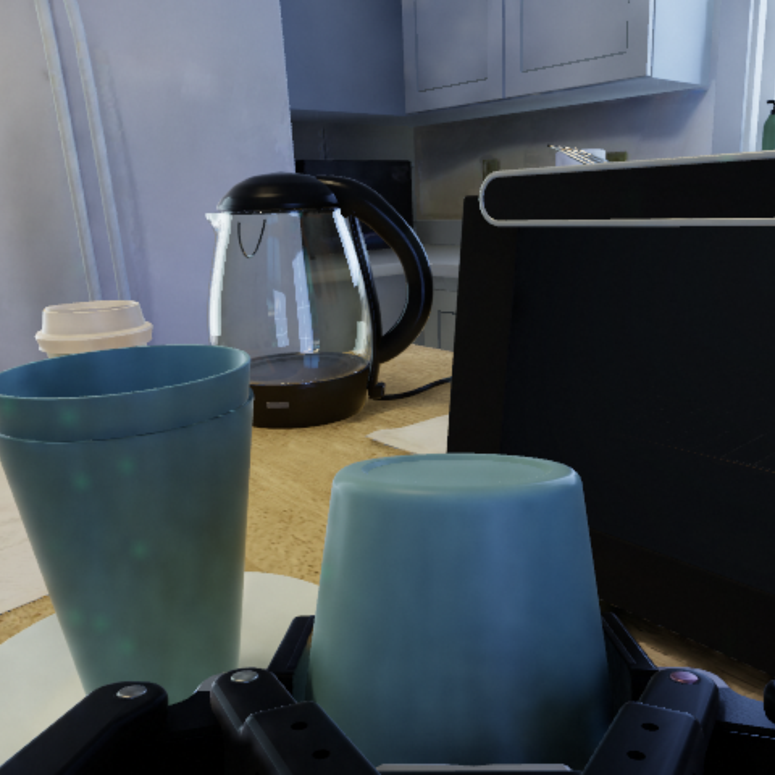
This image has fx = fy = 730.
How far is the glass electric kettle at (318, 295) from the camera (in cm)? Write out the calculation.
Physical span ≈ 22.6 cm
Endpoints: (317, 176), (321, 426)
Apparent span = √((321 - 317)² + (426 - 176)²) = 250 px
Distance = focal length · physical span / apparent span = 730 · 22.6 / 250 = 66.0 cm
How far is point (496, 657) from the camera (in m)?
0.129
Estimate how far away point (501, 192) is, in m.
0.322
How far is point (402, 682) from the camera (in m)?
0.130
